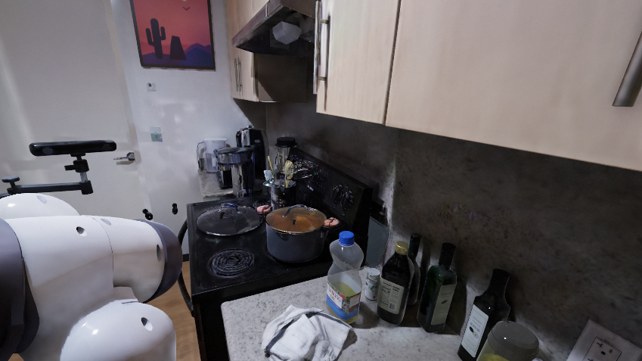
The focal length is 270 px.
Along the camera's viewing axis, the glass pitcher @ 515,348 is 545 mm out.
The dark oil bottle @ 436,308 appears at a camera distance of 742 mm.
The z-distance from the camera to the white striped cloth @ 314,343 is 670 mm.
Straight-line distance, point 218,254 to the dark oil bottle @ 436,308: 762 mm.
